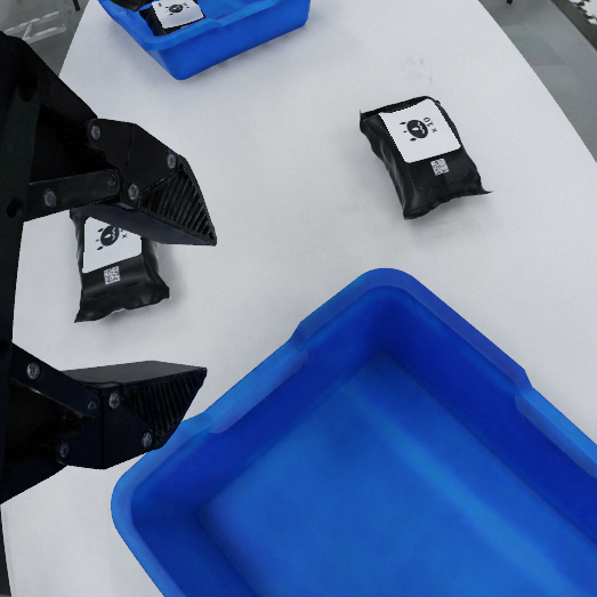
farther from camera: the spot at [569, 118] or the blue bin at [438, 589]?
spot at [569, 118]
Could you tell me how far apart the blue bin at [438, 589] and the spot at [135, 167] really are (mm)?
308
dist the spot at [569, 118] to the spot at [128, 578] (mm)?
1774
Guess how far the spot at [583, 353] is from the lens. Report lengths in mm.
340
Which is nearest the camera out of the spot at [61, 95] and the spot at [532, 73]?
spot at [61, 95]
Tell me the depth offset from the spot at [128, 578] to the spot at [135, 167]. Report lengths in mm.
-168
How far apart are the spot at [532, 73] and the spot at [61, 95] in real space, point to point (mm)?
558
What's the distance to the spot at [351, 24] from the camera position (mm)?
550
